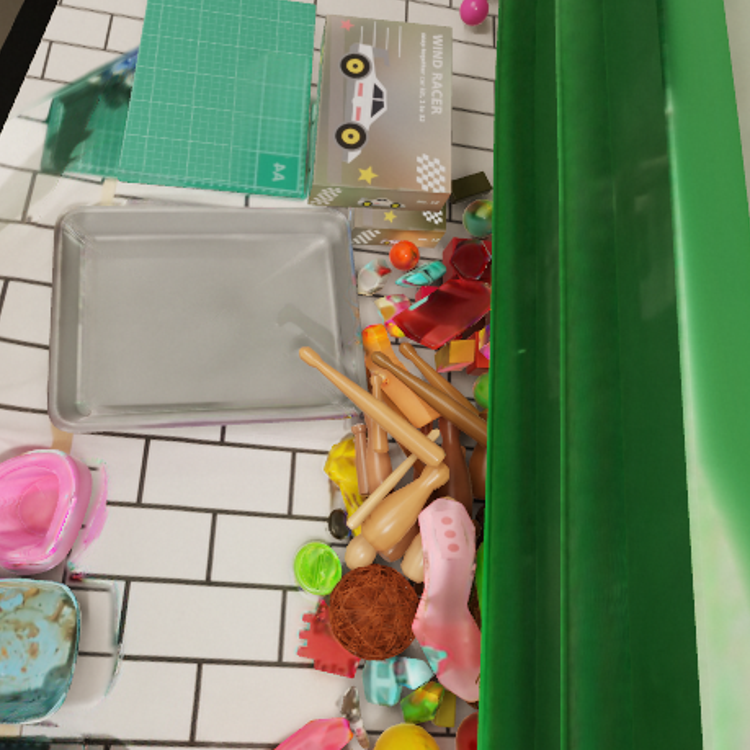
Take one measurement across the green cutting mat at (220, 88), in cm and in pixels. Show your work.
Real size ≈ 22.0 cm
Edge pixels: (132, 81), (310, 97)
Size in the image = √((310 − 132)² + (97 − 81)²) = 179 px
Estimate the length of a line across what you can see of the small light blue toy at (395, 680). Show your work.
Real size ≈ 6.9 cm
Edge pixels: (363, 686), (434, 674)
Size in the image = √((434 − 363)² + (686 − 674)²) = 72 px
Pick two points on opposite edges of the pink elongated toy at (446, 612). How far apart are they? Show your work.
Real size ≈ 17.5 cm
Edge pixels: (446, 498), (446, 687)
Size in the image = 687 − 498 = 189 px
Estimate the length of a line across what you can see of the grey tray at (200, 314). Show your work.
Real size ≈ 32.6 cm
Edge pixels: (51, 319), (361, 319)
Size in the image = 361 − 51 = 310 px
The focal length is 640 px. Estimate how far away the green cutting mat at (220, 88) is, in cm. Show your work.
Distance from the camera = focal length × real size / size in the image = 640 × 22.0 / 179 = 78.7 cm
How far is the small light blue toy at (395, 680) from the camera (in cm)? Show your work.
Distance from the camera = focal length × real size / size in the image = 640 × 6.9 / 72 = 61.3 cm
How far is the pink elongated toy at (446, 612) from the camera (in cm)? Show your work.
Distance from the camera = focal length × real size / size in the image = 640 × 17.5 / 189 = 59.3 cm
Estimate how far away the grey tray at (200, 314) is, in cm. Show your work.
Distance from the camera = focal length × real size / size in the image = 640 × 32.6 / 310 = 67.3 cm
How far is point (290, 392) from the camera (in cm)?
70.6
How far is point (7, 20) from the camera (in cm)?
164.6
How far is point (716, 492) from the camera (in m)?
0.308
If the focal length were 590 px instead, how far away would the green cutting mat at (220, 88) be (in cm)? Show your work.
Distance from the camera = focal length × real size / size in the image = 590 × 22.0 / 179 = 72.5 cm
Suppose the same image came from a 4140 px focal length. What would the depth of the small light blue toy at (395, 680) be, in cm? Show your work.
Distance from the camera = focal length × real size / size in the image = 4140 × 6.9 / 72 = 396.8 cm
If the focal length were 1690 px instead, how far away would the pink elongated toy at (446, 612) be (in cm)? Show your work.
Distance from the camera = focal length × real size / size in the image = 1690 × 17.5 / 189 = 156.5 cm
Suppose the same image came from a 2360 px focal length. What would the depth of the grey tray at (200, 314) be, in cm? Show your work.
Distance from the camera = focal length × real size / size in the image = 2360 × 32.6 / 310 = 248.2 cm
